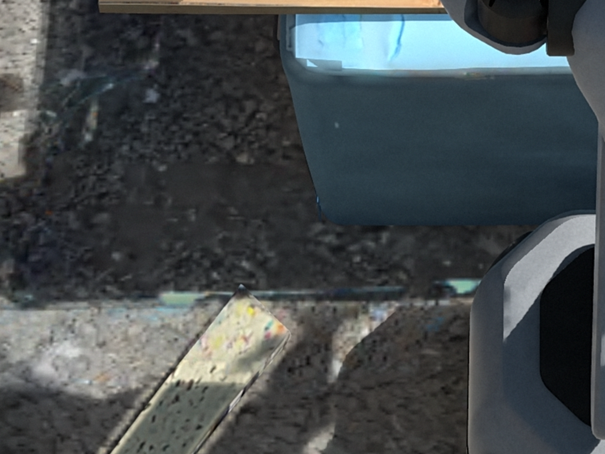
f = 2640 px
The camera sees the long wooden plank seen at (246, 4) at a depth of 3.96 meters.
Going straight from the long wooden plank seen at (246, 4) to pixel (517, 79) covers 0.42 meters.
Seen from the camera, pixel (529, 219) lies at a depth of 4.56 meters.
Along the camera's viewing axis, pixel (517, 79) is 3.99 meters out.
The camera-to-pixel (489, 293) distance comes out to 4.26 meters.
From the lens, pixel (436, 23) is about 3.96 meters away.
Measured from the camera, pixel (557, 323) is 4.19 meters away.
